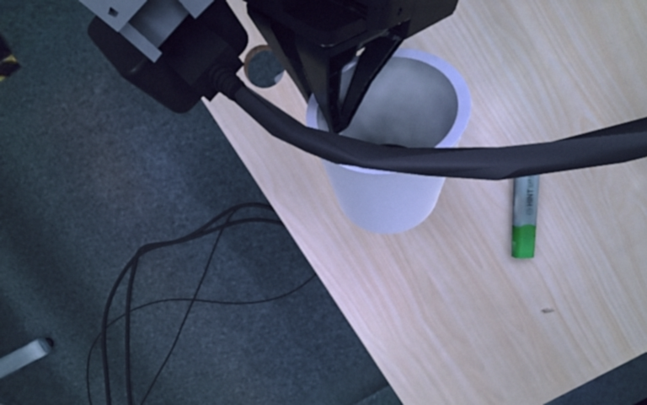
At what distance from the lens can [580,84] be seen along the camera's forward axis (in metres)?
0.319

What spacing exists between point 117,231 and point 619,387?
6.133 feet

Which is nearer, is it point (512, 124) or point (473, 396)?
point (512, 124)

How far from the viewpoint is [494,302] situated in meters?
0.351

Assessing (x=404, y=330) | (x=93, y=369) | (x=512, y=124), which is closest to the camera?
(x=512, y=124)

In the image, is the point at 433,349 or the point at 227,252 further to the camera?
the point at 227,252

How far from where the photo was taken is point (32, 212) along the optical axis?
100.2cm

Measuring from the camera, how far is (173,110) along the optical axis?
0.104 meters

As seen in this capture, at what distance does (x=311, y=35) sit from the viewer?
0.357ft

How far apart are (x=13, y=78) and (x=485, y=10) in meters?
1.405

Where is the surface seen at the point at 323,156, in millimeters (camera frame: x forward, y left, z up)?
(65, 0, 11)

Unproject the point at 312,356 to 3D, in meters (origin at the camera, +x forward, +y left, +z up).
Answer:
(1.025, 0.039, -0.562)

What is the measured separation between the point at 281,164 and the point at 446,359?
0.325m

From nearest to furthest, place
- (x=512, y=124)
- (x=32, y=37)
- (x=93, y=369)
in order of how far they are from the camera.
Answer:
(x=512, y=124) < (x=32, y=37) < (x=93, y=369)

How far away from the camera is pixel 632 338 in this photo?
0.350 metres

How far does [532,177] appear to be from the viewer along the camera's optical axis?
320 millimetres

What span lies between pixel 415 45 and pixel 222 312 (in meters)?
1.022

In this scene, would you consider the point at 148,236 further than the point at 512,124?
Yes

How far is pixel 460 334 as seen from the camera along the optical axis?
0.358 m

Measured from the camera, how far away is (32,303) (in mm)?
1042

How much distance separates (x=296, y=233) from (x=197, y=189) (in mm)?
743

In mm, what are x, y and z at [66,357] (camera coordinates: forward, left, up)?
(1062, 972, -586)

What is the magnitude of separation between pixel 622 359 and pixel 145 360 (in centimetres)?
131.8
